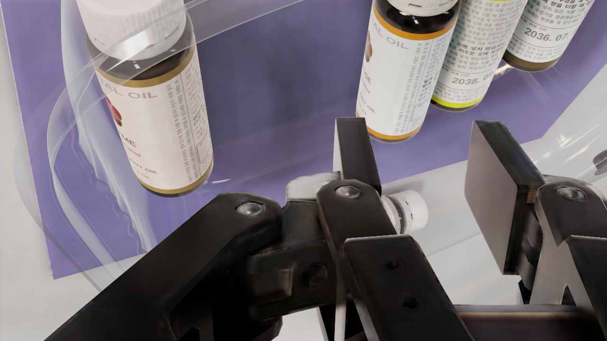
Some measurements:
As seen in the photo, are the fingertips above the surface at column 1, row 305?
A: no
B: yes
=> B: yes
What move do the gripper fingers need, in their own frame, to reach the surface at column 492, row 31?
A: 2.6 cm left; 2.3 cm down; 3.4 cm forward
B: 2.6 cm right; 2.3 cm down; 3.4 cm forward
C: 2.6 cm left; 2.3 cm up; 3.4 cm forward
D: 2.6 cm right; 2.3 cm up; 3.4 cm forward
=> D: 2.6 cm right; 2.3 cm up; 3.4 cm forward
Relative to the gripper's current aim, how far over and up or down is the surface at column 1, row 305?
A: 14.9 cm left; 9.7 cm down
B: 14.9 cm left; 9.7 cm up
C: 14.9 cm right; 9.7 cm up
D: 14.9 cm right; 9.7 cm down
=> A: 14.9 cm left; 9.7 cm down
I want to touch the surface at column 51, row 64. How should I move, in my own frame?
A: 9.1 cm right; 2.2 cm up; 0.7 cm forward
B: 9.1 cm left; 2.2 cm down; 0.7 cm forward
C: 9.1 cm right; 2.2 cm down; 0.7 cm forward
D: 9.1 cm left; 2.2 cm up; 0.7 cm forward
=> D: 9.1 cm left; 2.2 cm up; 0.7 cm forward
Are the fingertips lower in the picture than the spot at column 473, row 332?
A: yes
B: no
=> B: no
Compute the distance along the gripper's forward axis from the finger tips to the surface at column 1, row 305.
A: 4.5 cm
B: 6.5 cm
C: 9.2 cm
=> B: 6.5 cm
